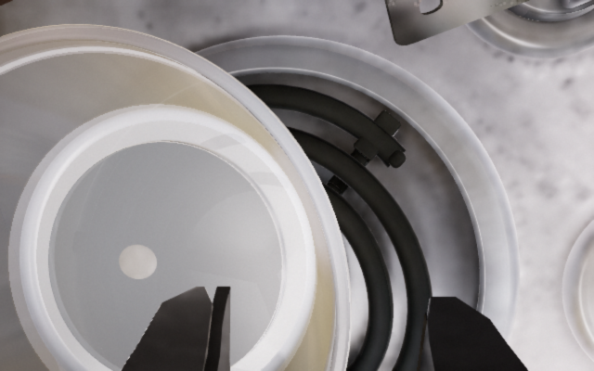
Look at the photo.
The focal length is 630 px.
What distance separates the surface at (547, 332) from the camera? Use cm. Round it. 18 cm
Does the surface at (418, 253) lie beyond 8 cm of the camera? yep
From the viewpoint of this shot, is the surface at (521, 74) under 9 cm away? nope
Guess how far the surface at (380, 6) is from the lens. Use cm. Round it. 18 cm
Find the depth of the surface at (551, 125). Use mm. 173 mm
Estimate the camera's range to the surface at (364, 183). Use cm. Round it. 16 cm
